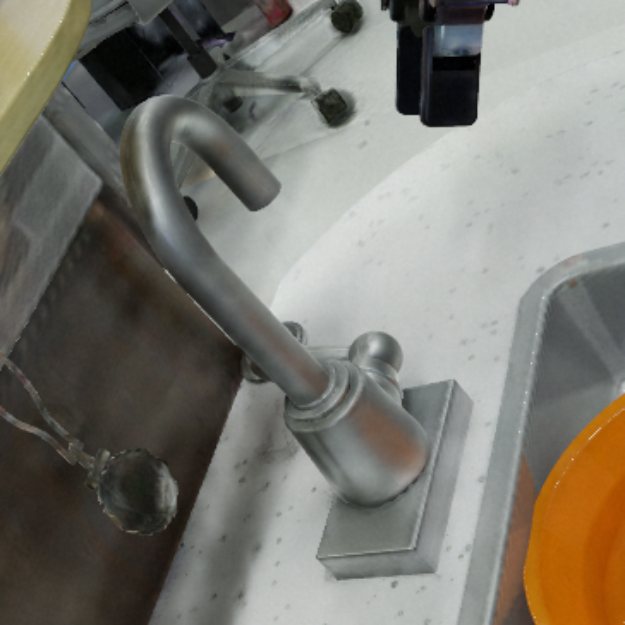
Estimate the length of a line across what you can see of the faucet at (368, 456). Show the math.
True span: about 9.1 cm
Edges: (347, 579), (384, 372)
Span in pixels = sqrt((384 - 347)^2 + (579 - 372)^2) = 210 px
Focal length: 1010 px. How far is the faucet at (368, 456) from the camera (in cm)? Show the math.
Depth = focal length * true span / span in pixels = 1010 * 9.1 / 210 = 43.8 cm
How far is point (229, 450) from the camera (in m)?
0.555
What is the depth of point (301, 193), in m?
1.966
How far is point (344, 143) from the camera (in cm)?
198.9
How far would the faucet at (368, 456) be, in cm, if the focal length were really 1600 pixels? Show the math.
Depth = focal length * true span / span in pixels = 1600 * 9.1 / 210 = 69.3 cm
